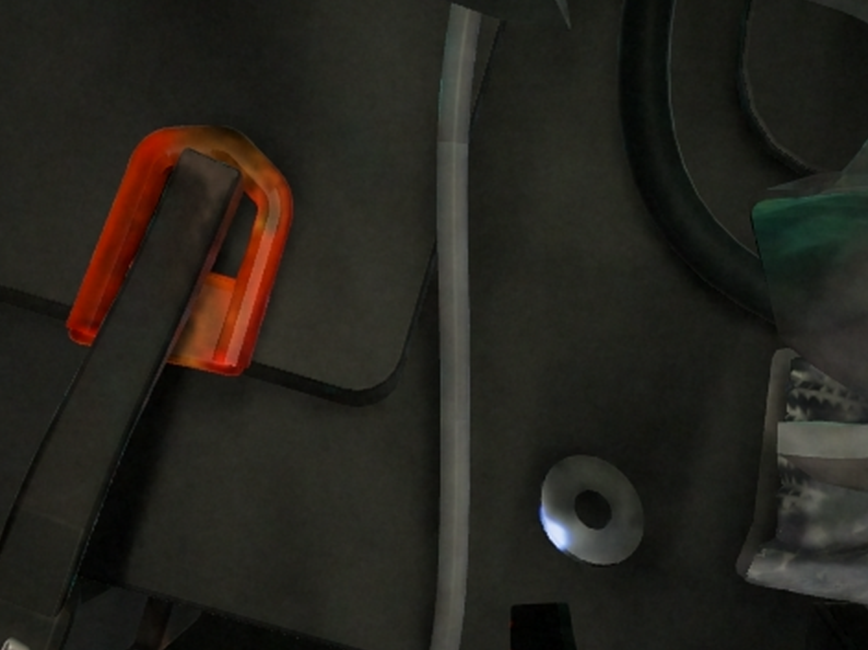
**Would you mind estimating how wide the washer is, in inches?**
roughly 0.8 inches

